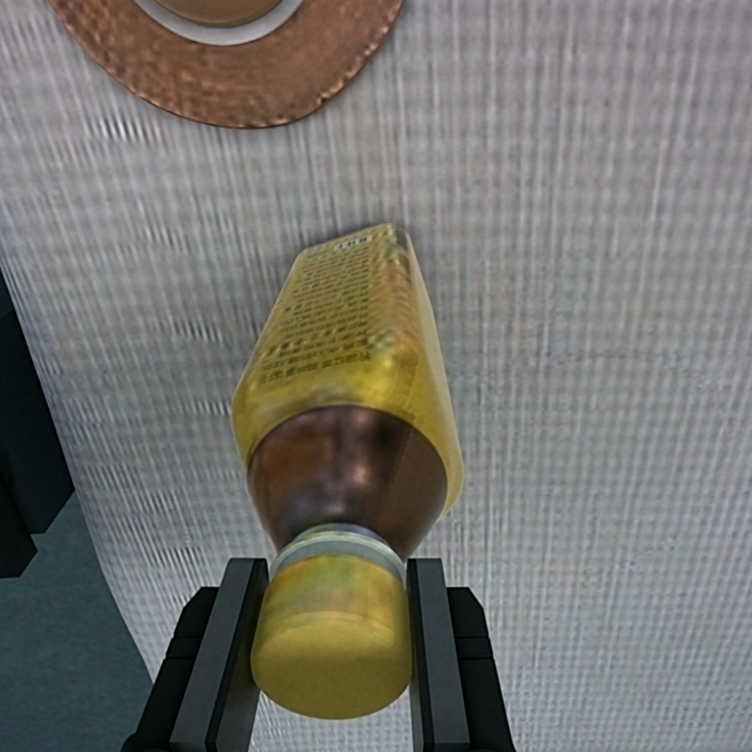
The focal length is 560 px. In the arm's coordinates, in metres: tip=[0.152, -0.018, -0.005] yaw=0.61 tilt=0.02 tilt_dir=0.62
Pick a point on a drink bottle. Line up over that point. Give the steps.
Drink bottle: at (359, 482)
Where the gripper would land: (336, 601)
Gap right in the picture ≈ 0.005 m
Gap up in the picture ≈ 0.017 m
Picture right, in the arm's axes = (cos(yaw), sin(yaw)) = (cos(0.61), sin(0.61)) = (0.820, 0.573)
Picture up, in the arm's axes = (-sin(yaw), cos(yaw)) = (-0.573, 0.820)
Move = gap right × picture right + gap up × picture up = 0.005 × (0.820, 0.573) + 0.017 × (-0.573, 0.820) = (-0.006, 0.017) m
Goal = tip + move = (0.152, -0.018) + (-0.006, 0.017) = (0.146, -0.001) m
Length of the move = √((-0.006)² + 0.017²) = 0.018 m
Lined up before the move (within 0.02 m)? 0.018 < 0.02, so yes
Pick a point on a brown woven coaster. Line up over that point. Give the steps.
Brown woven coaster: at (153, 58)
Where the gripper would land: (336, 601)
Gap right in the picture ≈ -0.084 m
Gap up in the picture ≈ 0.101 m
Picture right, in the arm's axes = (cos(yaw), sin(yaw)) = (cos(0.61), sin(0.61)) = (0.820, 0.573)
Picture up, in the arm's axes = (-sin(yaw), cos(yaw)) = (-0.573, 0.820)
Move = gap right × picture right + gap up × picture up = -0.084 × (0.820, 0.573) + 0.101 × (-0.573, 0.820) = (-0.127, 0.035) m
Goal = tip + move = (0.152, -0.018) + (-0.127, 0.035) = (0.025, 0.017) m
Length of the move = √((-0.127)² + 0.035²) = 0.132 m
Lined up before the move (within 0.02 m)? 0.132 ≥ 0.02, so no
